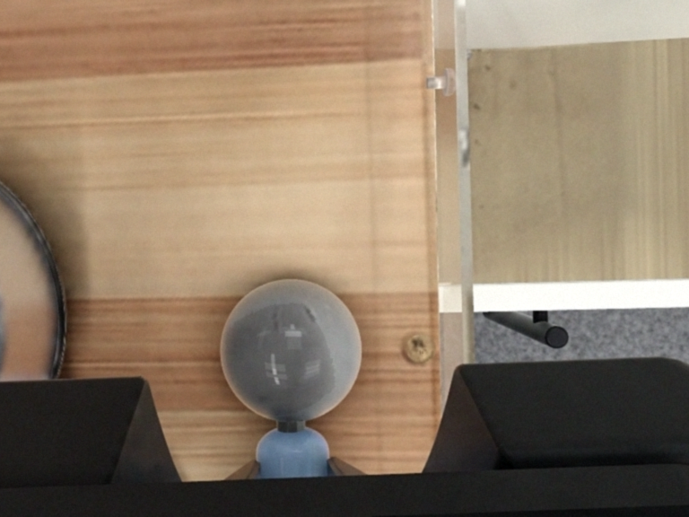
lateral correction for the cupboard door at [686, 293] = Right.
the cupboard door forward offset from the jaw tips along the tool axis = 11 cm.
